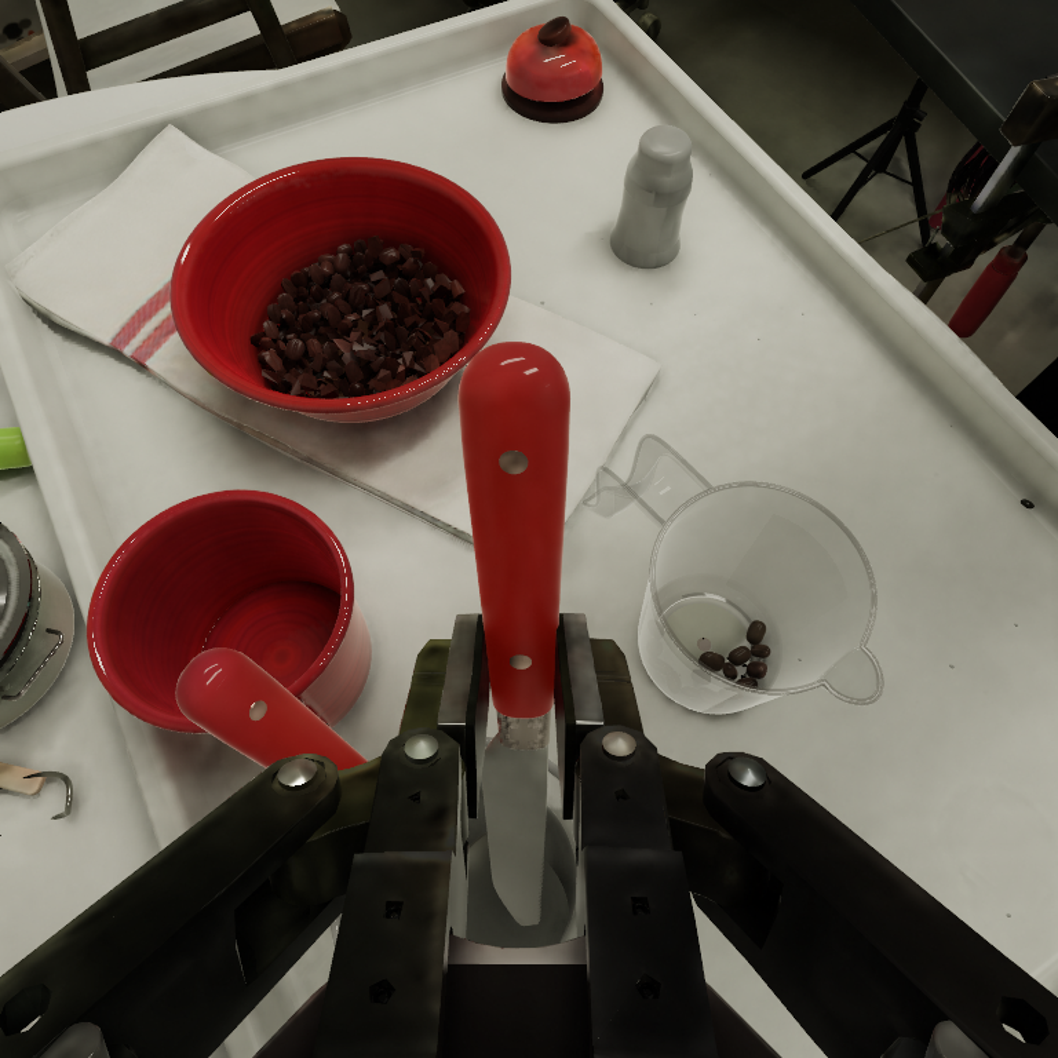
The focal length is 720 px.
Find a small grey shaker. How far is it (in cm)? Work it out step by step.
Pixel: (666, 148)
Edge pixels: (622, 190), (685, 203)
Span in pixels = √((685 - 622)² + (203 - 190)²) = 64 px
Physical span ≈ 3.6 cm
Depth = focal length · physical span / span in pixels = 720 · 3.6 / 64 = 40.5 cm
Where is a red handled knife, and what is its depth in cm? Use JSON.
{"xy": [524, 407], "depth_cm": 10.6}
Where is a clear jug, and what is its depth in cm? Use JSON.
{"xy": [776, 576], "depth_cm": 31.5}
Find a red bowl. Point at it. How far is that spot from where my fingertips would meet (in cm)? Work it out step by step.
Where the fingertips would meet: at (521, 654), depth ≈ 15.6 cm
Red bowl: at (237, 254), depth ≈ 37.7 cm
Ahead = object depth - fingertip depth = 37.7 - 15.6 = 22.1 cm
Right of the fingertips ≈ -15.2 cm
Down from the fingertips ≈ -17.2 cm
Total distance = √(ahead² + right² + down²) = √(22.1² + (-15.2)² + (-17.2)²) = 31.9 cm
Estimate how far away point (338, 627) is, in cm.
25.3
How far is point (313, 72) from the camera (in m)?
0.47
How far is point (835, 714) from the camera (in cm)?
32.3
